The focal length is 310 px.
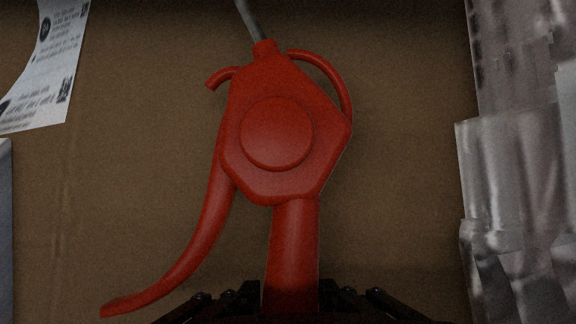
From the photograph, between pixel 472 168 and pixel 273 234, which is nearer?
pixel 273 234

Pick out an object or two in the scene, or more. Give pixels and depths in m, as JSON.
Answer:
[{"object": "red air blow gun", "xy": [298, 133], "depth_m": 0.128}, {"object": "white label strip", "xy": [49, 55], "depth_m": 0.189}]

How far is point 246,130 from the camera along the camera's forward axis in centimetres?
12.8

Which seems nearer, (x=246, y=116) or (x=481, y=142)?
(x=246, y=116)

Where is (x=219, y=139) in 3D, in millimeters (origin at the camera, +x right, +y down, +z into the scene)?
(-31, -10, 138)

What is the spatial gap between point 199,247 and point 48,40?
16.8 centimetres

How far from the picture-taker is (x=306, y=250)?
12.7 cm

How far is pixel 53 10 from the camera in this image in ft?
0.63

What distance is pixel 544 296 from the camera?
0.383 feet

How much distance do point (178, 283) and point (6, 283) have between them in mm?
120

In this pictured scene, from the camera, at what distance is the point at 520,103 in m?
0.14

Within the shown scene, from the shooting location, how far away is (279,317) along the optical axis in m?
0.09

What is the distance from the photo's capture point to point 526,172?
12.8 cm

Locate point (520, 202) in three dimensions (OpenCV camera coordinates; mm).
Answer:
(98, 17, 130)

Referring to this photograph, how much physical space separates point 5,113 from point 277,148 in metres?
0.18

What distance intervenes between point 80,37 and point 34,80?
0.124 ft

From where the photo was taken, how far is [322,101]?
0.13m

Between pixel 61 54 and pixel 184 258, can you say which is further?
pixel 61 54
